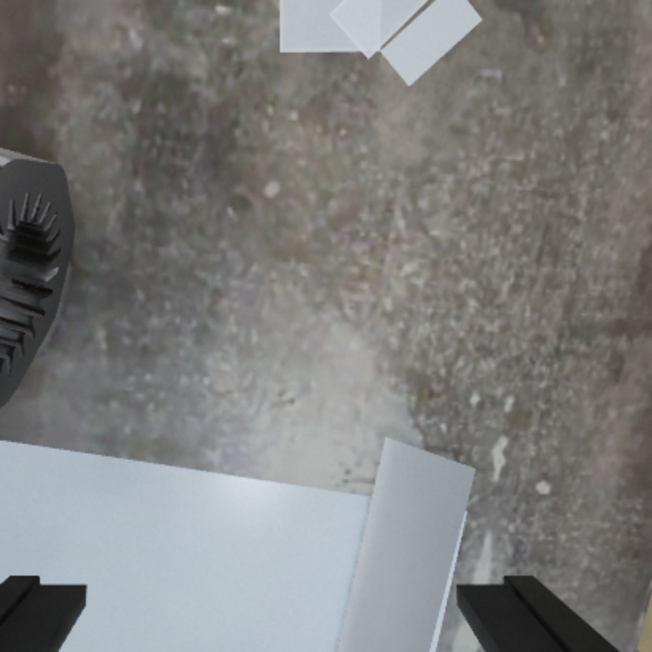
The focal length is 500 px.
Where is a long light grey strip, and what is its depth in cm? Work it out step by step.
Location: (407, 573)
Opposite edges: (346, 605), (435, 625)
Size in pixels = sqrt((435 - 346)**2 + (625 - 605)**2) = 91 px
True size ~ 4.5 cm
Distance from the camera = focal length * true size / size in pixels = 500 * 4.5 / 91 = 24.7 cm
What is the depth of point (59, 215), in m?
0.198
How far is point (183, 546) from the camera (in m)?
0.241
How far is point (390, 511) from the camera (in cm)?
23.6
